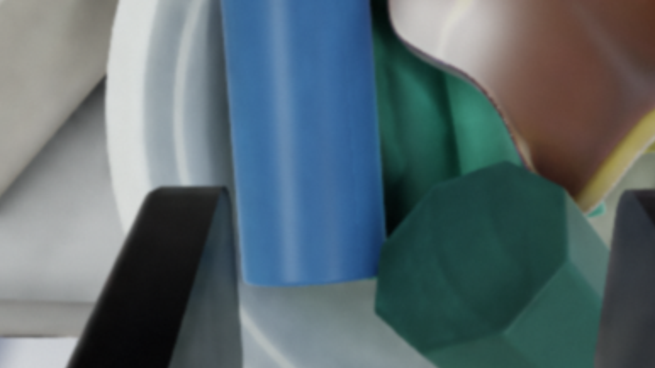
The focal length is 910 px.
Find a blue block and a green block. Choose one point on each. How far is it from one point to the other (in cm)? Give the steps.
Blue block: pixel (272, 92), depth ≈ 16.6 cm
Green block: pixel (503, 250), depth ≈ 15.6 cm
Difference in the image plane ≈ 5.0 cm
Depth difference = 16.6 - 15.6 = 1.0 cm
Straight-line distance = √(difference in the image plane² + depth difference²) = √(5.0² + 1.0²) = 5.1 cm
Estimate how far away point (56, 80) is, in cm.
21.3
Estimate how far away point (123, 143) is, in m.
0.17
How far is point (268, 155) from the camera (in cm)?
16.7
